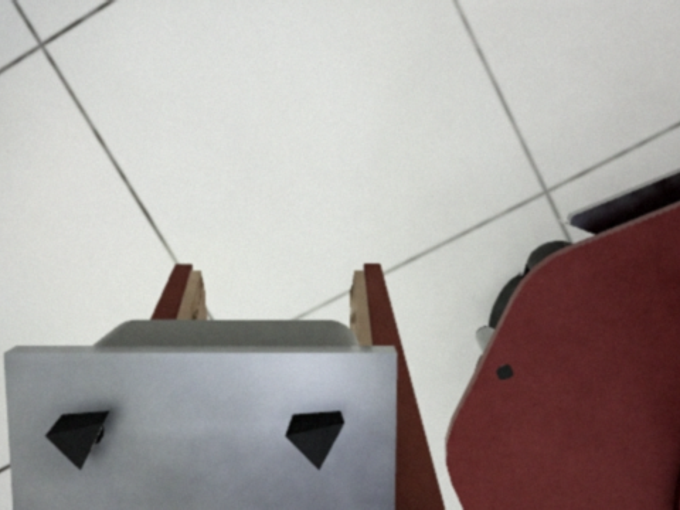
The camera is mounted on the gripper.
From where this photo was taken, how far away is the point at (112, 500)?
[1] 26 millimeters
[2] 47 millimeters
2
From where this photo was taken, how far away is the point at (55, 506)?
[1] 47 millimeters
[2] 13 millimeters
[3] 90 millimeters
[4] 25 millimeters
1
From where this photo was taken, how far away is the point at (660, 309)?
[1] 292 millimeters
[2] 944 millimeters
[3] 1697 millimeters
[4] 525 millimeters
4
